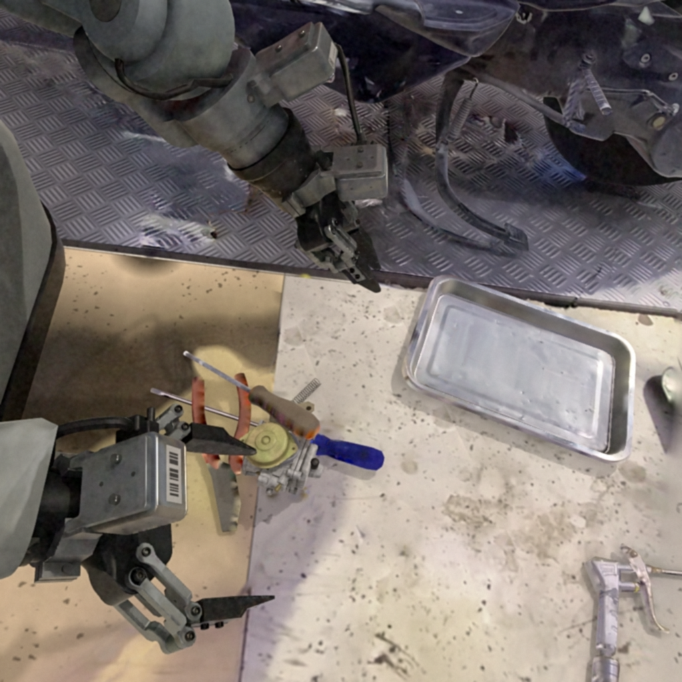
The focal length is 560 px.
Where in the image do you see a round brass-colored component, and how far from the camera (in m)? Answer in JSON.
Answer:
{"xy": [270, 445], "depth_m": 0.578}

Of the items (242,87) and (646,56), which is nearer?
(242,87)

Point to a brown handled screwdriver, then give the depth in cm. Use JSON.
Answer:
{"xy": [275, 405], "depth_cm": 60.5}

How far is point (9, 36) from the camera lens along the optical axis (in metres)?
1.034

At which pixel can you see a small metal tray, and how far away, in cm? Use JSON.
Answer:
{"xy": [569, 361], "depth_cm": 80.3}

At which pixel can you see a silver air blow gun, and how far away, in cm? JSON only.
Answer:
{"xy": [607, 589], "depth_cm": 61.5}

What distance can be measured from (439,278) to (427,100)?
0.492m

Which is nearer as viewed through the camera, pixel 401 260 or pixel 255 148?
pixel 255 148

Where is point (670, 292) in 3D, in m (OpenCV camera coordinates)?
(0.540, -0.080, 0.913)

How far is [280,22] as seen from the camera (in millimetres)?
666

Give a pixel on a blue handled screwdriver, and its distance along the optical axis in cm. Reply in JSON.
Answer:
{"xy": [364, 460], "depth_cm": 64.9}

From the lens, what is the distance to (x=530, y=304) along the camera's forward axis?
818mm

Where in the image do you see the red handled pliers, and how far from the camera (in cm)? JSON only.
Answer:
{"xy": [222, 475], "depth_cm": 62.7}

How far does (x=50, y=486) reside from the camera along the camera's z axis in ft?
0.935

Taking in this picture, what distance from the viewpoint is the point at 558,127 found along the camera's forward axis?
93.1cm

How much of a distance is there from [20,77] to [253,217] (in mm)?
513

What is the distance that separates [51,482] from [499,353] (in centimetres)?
63.1

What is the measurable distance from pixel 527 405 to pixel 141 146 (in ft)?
2.405

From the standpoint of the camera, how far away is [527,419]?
0.739 meters

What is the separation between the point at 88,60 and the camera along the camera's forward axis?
1.252 feet

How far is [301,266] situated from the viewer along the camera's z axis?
0.830m

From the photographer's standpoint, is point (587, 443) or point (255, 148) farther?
point (587, 443)

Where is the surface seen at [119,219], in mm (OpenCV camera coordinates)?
(-330, -181, 829)
